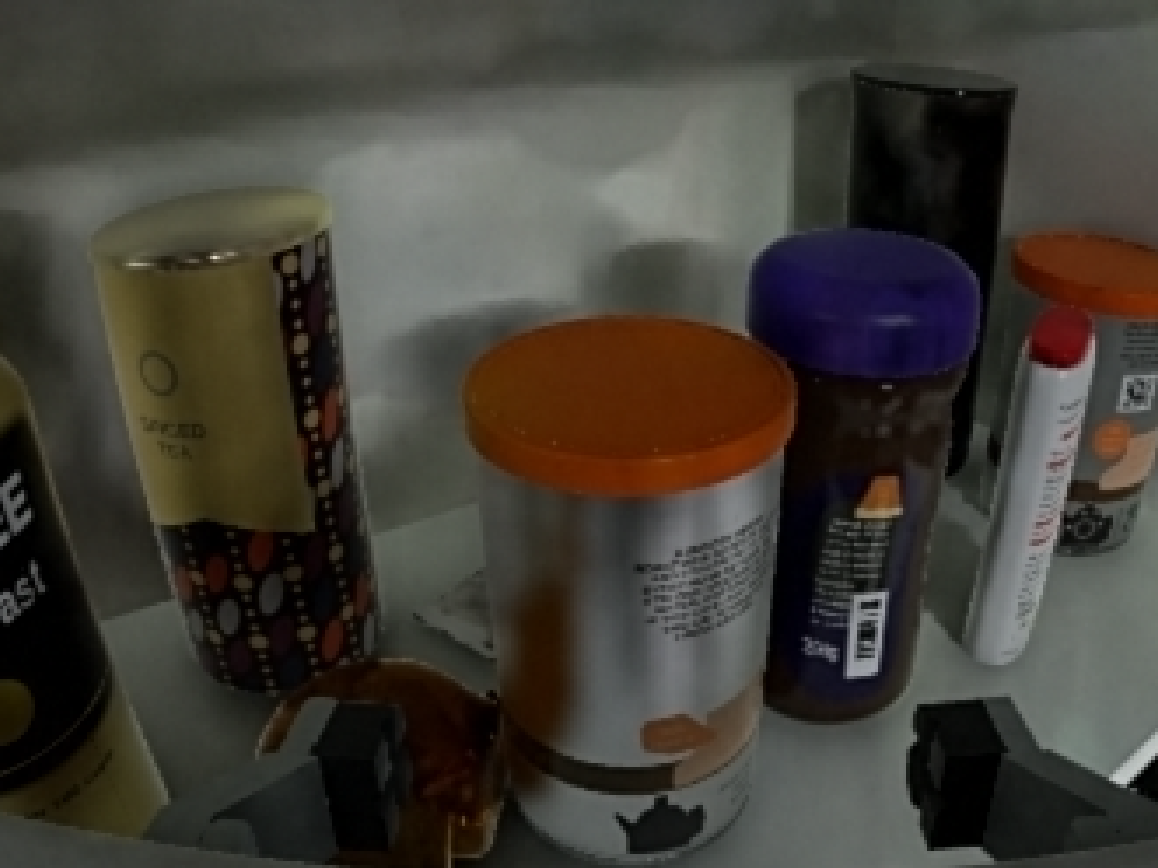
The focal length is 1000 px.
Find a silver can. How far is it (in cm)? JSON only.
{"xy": [603, 579], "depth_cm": 20.7}
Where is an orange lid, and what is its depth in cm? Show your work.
Location: (596, 425)
Endpoints: (462, 406), (793, 406)
Span in pixels = 793 − 462 = 331 px
True span ≈ 7.1 cm
Depth = focal length × true span / span in pixels = 1000 × 7.1 / 331 = 21.5 cm
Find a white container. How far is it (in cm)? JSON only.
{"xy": [1033, 418], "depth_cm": 28.2}
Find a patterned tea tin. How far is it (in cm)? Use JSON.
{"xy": [246, 460], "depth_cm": 27.0}
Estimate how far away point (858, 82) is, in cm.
38.0
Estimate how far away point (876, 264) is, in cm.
25.4
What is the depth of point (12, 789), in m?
0.188
